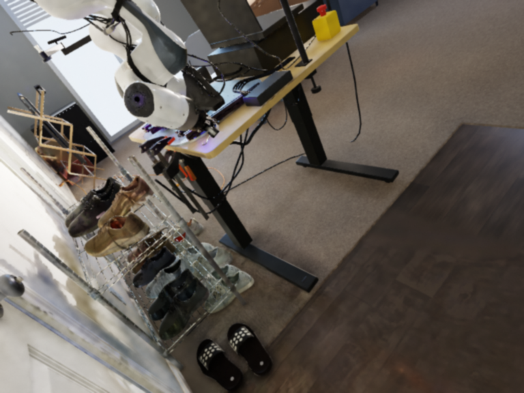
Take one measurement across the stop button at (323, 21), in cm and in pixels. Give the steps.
Real size ≈ 10.1 cm
Opposite edges: (313, 25), (338, 18)
Apparent size = √((338 − 313)² + (25 − 18)²) = 26 px
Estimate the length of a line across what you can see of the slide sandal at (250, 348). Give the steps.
Real size ≈ 9.4 cm
Opposite edges: (241, 356), (259, 341)
Apparent size = √((259 − 241)² + (356 − 341)²) = 23 px
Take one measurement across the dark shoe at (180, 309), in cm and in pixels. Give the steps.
Real size ≈ 10.8 cm
Opposite edges: (171, 302), (190, 317)
Apparent size = √((190 − 171)² + (317 − 302)²) = 24 px
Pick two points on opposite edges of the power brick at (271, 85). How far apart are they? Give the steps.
Real size ≈ 19.3 cm
Opposite edges: (247, 106), (289, 70)
Apparent size = √((289 − 247)² + (106 − 70)²) = 55 px
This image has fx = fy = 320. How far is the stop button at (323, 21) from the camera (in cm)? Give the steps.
Distance from the camera = focal length × real size / apparent size = 320 × 10.1 / 26 = 124.3 cm
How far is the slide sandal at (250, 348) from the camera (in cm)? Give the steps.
Distance from the camera = focal length × real size / apparent size = 320 × 9.4 / 23 = 130.8 cm
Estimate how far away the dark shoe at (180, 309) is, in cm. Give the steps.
Distance from the camera = focal length × real size / apparent size = 320 × 10.8 / 24 = 144.0 cm
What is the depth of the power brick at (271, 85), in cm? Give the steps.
Distance from the camera = focal length × real size / apparent size = 320 × 19.3 / 55 = 112.3 cm
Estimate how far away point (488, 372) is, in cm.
98.2
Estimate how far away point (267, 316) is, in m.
1.44
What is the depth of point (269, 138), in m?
2.77
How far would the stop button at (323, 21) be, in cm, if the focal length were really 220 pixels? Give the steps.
Distance from the camera = focal length × real size / apparent size = 220 × 10.1 / 26 = 85.5 cm
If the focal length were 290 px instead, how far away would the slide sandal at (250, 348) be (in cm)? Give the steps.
Distance from the camera = focal length × real size / apparent size = 290 × 9.4 / 23 = 118.5 cm
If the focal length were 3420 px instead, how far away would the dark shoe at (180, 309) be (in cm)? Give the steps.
Distance from the camera = focal length × real size / apparent size = 3420 × 10.8 / 24 = 1539.0 cm
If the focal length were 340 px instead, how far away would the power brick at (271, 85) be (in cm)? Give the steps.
Distance from the camera = focal length × real size / apparent size = 340 × 19.3 / 55 = 119.3 cm
